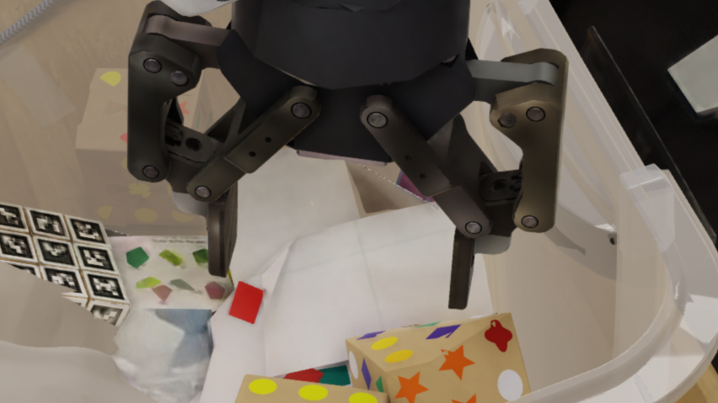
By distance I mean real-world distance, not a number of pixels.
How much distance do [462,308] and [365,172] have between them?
0.20 meters

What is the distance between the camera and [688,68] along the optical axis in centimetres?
212.8

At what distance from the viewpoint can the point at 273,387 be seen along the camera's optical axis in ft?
2.85

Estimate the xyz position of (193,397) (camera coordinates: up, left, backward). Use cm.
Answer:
(-8.1, 6.9, -95.1)

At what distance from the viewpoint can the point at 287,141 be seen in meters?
0.75

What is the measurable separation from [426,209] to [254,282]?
78mm

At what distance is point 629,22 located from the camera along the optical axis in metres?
2.22

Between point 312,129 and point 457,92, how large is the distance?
52 mm

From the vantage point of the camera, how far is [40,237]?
37.17 inches

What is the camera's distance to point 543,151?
73.9cm

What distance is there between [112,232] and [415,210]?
134mm

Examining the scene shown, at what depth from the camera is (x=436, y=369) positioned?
0.87 metres

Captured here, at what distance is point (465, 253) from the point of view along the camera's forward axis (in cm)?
78.0

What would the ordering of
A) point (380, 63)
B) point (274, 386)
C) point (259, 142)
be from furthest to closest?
point (274, 386) → point (259, 142) → point (380, 63)

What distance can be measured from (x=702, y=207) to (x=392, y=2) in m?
1.41

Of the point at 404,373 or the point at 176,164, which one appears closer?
the point at 176,164

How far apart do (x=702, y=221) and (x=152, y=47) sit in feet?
0.69

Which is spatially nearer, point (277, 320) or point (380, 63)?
point (380, 63)

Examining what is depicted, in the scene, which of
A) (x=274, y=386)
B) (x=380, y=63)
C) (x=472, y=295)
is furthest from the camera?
(x=472, y=295)

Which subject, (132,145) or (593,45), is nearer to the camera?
(132,145)

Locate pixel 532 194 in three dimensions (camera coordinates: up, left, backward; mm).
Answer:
(2, -57, -753)

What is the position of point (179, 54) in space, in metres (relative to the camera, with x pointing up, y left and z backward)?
(0.048, 0.058, -0.740)

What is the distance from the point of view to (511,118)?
730mm
